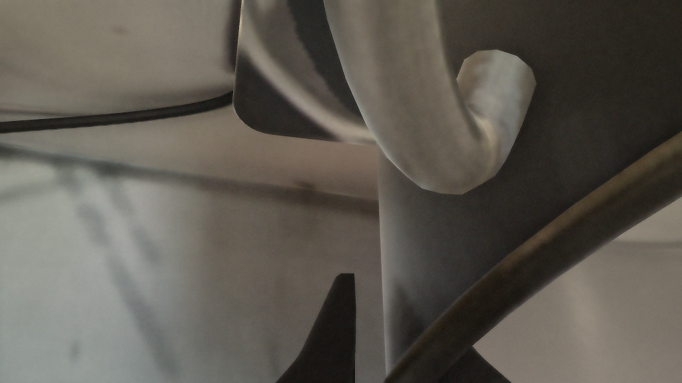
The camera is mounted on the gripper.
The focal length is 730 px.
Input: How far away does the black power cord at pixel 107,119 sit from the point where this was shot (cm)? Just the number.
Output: 43.3
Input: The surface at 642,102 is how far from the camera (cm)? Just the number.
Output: 7.0
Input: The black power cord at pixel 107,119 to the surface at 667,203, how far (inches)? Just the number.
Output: 16.1
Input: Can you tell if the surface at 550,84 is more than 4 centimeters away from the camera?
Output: Yes
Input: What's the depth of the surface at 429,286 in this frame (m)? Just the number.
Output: 0.103
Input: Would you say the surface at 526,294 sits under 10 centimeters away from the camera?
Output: Yes
